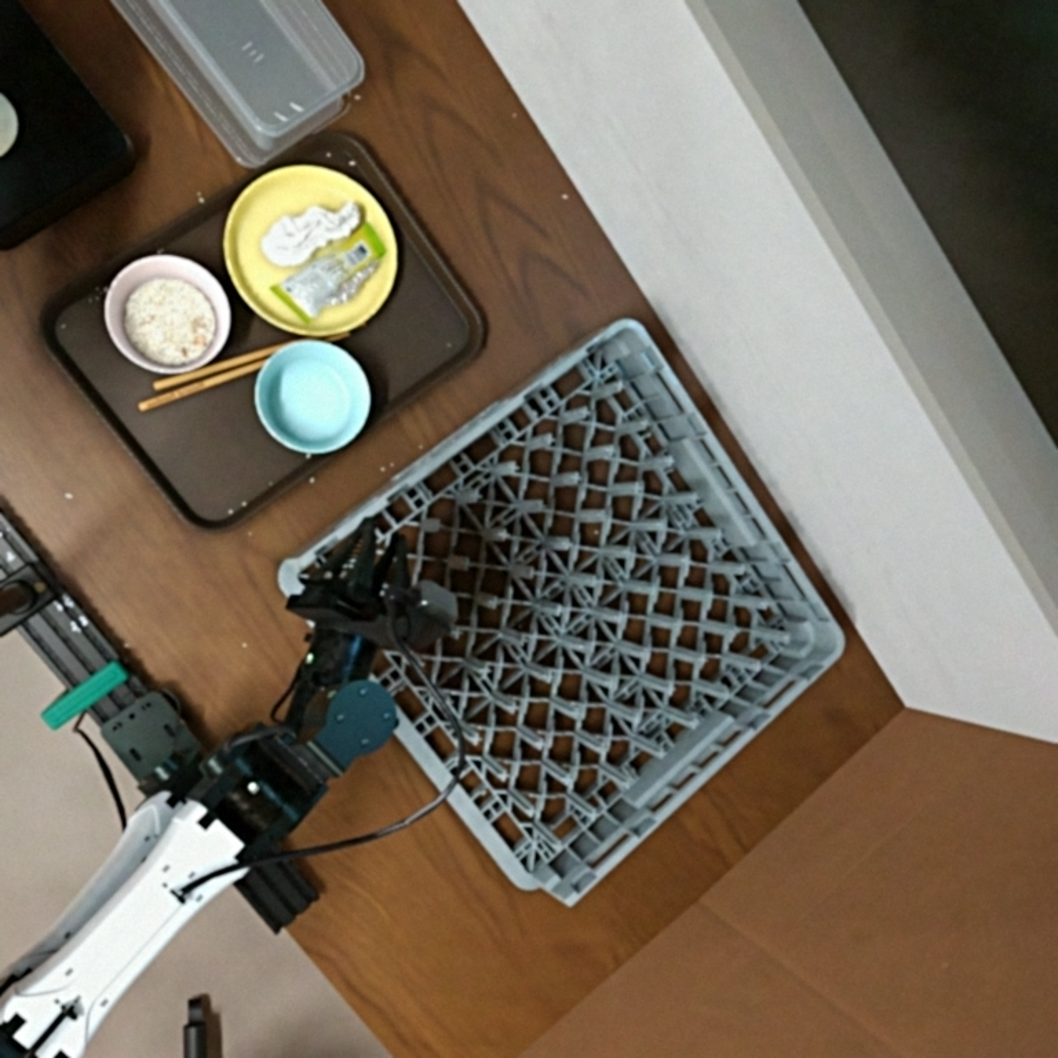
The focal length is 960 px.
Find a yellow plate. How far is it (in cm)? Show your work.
Pixel: (245, 219)
Endpoints: (248, 188), (373, 313)
Apparent span = sqrt((373 - 248)**2 + (313 - 188)**2) = 177 px
True span ~ 18.4 cm
Distance = focal length * true span / apparent span = 960 * 18.4 / 177 = 99.8 cm
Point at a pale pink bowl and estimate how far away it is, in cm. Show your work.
Pixel: (167, 265)
Endpoints: (168, 256), (168, 371)
Apparent span = 371 - 256 = 115 px
True span ~ 11.7 cm
Distance = focal length * true span / apparent span = 960 * 11.7 / 115 = 97.7 cm
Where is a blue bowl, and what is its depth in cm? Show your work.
Pixel: (320, 416)
Endpoints: (256, 396), (368, 396)
Apparent span = 368 - 256 = 112 px
True span ~ 11.8 cm
Distance = focal length * true span / apparent span = 960 * 11.8 / 112 = 101.1 cm
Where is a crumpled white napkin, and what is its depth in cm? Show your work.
Pixel: (288, 250)
Endpoints: (266, 256), (352, 203)
Apparent span = sqrt((352 - 266)**2 + (256 - 203)**2) = 101 px
True span ~ 11.3 cm
Distance = focal length * true span / apparent span = 960 * 11.3 / 101 = 107.4 cm
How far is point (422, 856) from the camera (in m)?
1.118
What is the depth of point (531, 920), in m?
1.160
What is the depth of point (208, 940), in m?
1.766
